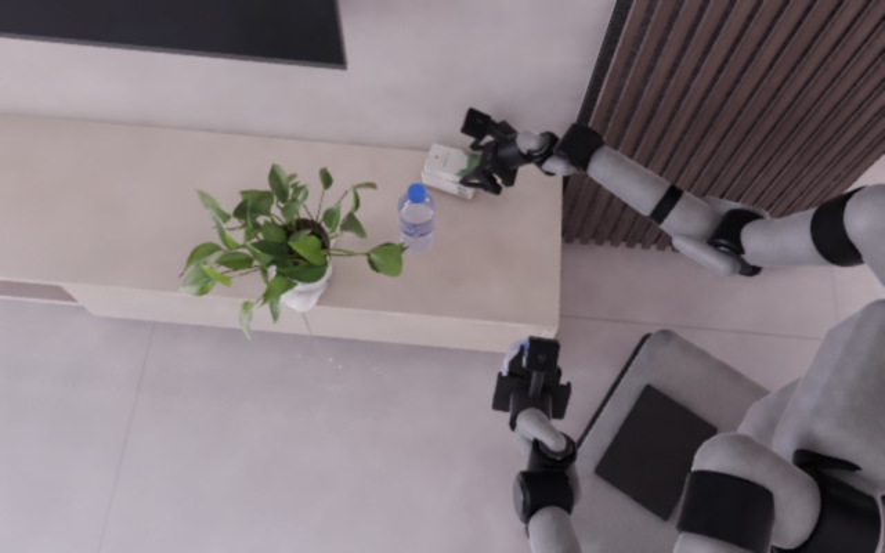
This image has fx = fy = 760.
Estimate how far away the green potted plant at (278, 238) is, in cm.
122.4
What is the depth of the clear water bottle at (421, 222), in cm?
132.0
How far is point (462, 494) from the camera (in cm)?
153.2
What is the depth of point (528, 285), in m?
1.403
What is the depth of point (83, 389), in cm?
159.1
